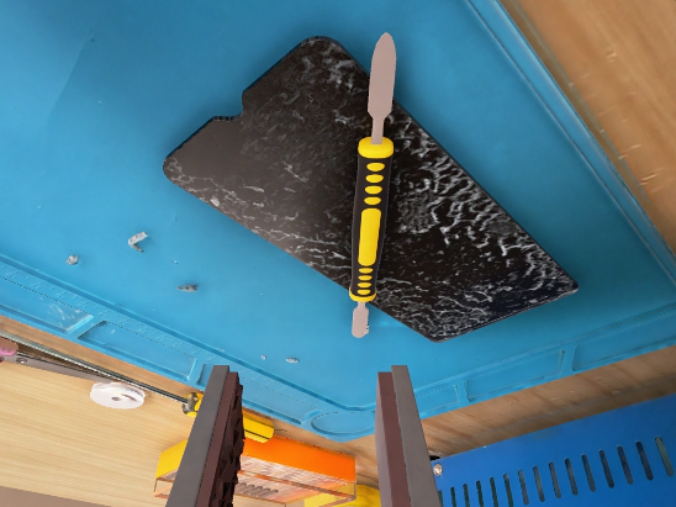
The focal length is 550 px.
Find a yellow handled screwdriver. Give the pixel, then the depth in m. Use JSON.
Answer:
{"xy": [188, 406], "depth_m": 0.321}

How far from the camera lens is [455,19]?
0.14 m

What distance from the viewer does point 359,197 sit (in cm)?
17.4

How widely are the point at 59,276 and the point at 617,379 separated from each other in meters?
0.29

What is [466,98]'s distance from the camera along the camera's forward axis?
158 millimetres

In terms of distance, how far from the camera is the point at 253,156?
0.554 feet

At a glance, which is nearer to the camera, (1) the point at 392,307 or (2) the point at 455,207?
(2) the point at 455,207

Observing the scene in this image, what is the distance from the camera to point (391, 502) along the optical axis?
0.09 metres

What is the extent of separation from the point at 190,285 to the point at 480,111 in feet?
0.45

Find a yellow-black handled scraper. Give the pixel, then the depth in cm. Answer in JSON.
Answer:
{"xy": [381, 154], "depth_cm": 15.8}

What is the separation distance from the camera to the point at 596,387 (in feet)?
1.07

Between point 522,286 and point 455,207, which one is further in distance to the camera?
point 522,286

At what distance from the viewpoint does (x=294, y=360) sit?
0.936ft

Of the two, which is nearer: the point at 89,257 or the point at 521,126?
the point at 521,126

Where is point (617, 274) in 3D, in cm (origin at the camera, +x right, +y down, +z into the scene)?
(11.5, 0.9, 22.8)

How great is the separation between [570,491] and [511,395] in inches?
2.39

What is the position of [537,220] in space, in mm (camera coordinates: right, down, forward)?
(72, -12, 201)

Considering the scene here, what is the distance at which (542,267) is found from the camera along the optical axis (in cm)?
21.9

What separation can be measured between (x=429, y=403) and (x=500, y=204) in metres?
0.18
